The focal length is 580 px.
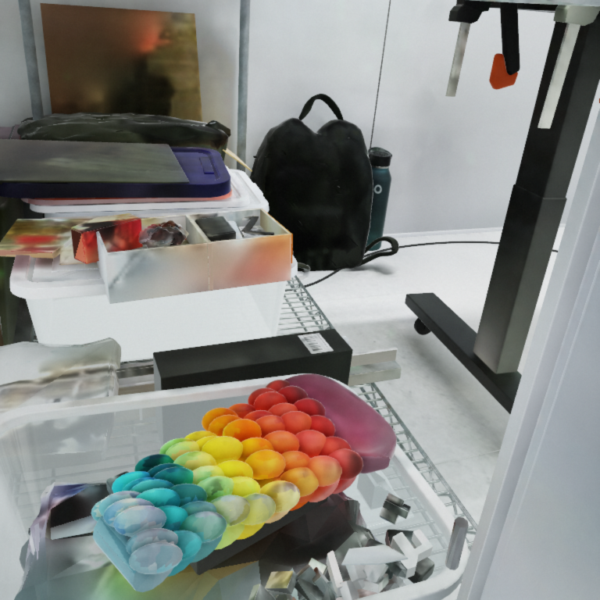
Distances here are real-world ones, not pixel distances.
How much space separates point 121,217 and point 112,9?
797mm

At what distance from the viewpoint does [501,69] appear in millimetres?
1013

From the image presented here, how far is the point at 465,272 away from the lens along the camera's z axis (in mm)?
1781

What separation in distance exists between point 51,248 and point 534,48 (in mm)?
1657

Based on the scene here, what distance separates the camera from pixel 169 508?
44.1cm

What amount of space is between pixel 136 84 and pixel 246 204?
1.879 ft

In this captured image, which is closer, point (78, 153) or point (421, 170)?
point (78, 153)

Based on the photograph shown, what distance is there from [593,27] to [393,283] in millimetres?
912

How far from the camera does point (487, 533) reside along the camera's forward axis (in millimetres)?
408

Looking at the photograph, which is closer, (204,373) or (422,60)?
(204,373)

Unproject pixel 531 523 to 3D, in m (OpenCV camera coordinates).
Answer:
(0.149, 0.143, 0.376)

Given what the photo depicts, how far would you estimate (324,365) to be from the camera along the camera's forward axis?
31.42 inches

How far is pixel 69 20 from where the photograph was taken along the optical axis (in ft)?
4.570

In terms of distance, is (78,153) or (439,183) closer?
(78,153)

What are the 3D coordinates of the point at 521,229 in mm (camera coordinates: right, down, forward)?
(380, -121, 1003)

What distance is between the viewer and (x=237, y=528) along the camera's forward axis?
48.5cm

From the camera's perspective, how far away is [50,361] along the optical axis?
2.713 feet

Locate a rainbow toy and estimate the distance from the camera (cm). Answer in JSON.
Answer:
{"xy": [305, 433], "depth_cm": 55.2}
